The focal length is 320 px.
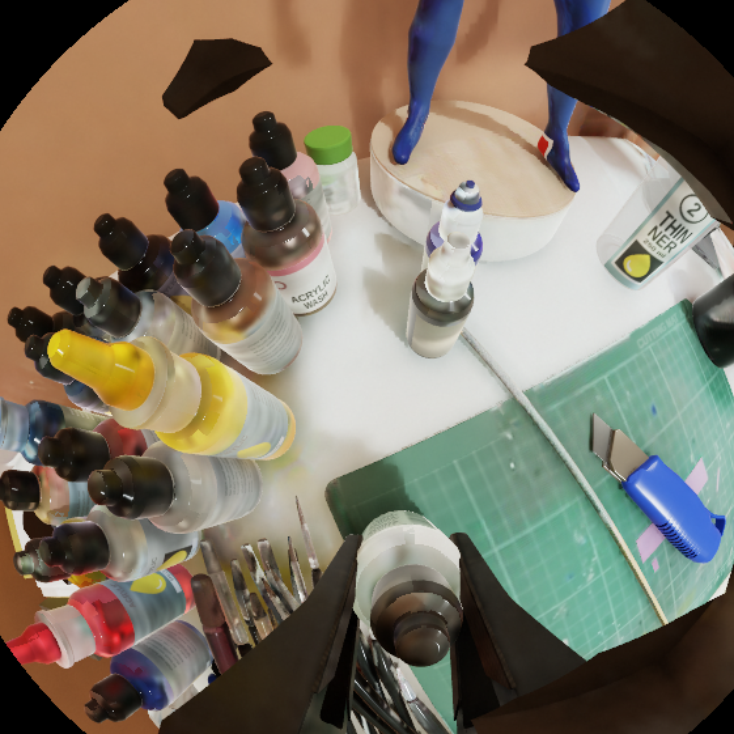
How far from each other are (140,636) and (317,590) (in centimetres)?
10.4

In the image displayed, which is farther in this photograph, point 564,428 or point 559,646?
point 564,428

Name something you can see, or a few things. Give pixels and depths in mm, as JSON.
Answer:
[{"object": "brown paint bottle", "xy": [274, 238], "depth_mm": 113}, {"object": "blue utility knife", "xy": [683, 533], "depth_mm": 96}, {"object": "light grey paint bottle", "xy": [186, 499], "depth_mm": 87}, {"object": "tall yellow paint bottle", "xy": [217, 403], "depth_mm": 81}, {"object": "small ink bottle", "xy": [448, 281], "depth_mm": 96}]

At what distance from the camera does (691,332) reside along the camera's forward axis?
0.478 feet

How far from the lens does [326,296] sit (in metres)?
0.158

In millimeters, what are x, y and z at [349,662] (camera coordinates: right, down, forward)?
(-6, 82, 61)

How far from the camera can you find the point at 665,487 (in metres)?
0.108

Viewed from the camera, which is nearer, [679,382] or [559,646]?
[559,646]

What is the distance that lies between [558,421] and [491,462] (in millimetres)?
42

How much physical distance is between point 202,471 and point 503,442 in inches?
5.06

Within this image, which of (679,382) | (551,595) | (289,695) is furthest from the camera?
(679,382)

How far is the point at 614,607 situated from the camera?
0.102m

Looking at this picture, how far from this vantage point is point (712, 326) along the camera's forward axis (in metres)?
0.127

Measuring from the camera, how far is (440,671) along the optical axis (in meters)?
0.104

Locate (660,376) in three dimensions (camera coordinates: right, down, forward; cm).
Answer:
(18.3, 0.3, 14.0)

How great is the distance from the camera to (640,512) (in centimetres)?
11.8

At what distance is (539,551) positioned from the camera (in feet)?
0.394
